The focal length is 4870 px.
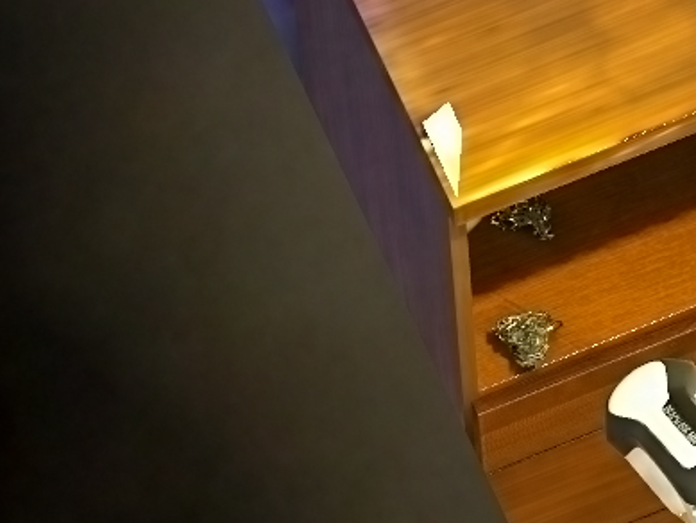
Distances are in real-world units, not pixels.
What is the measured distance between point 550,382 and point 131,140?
1627mm

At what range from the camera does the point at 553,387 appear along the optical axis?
4.397m

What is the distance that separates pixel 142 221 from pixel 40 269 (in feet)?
0.212

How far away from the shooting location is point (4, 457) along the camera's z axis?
2716 mm

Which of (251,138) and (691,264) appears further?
(691,264)

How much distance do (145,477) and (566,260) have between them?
1.766 metres

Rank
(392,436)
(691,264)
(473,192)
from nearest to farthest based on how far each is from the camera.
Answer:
(392,436) → (473,192) → (691,264)

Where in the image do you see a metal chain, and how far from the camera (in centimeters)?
[519, 337], 436.5 centimeters

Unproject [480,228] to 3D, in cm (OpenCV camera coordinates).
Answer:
(12.1, -3.0, 446.0)

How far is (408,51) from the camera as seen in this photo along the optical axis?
13.495 ft

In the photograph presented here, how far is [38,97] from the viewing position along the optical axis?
2.825m

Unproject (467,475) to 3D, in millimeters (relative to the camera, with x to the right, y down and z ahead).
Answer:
(66, 118, 2692)

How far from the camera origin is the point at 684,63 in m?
4.091

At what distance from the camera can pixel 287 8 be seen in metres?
4.494

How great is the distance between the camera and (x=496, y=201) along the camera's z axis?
4.059m

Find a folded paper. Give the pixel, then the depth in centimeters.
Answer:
(442, 129), 407.0 centimeters

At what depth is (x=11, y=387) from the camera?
2736 millimetres

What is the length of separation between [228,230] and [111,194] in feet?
0.236
